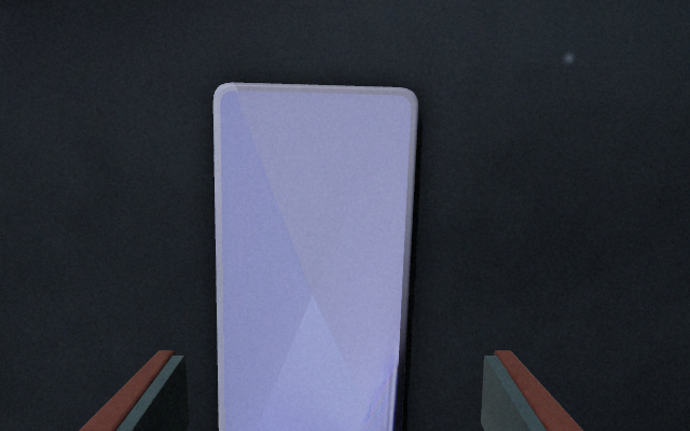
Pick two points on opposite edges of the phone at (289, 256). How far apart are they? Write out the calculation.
Real size ≈ 7.2 cm
Edge pixels: (215, 256), (410, 256)
Apparent size = 410 - 215 = 195 px
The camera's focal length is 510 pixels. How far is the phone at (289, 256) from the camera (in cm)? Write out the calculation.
Depth = focal length × real size / apparent size = 510 × 7.2 / 195 = 18.8 cm
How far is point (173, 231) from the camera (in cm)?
19.3
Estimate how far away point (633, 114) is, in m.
0.187
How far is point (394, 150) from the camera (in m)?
0.179
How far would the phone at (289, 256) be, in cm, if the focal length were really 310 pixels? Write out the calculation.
Depth = focal length × real size / apparent size = 310 × 7.2 / 195 = 11.4 cm
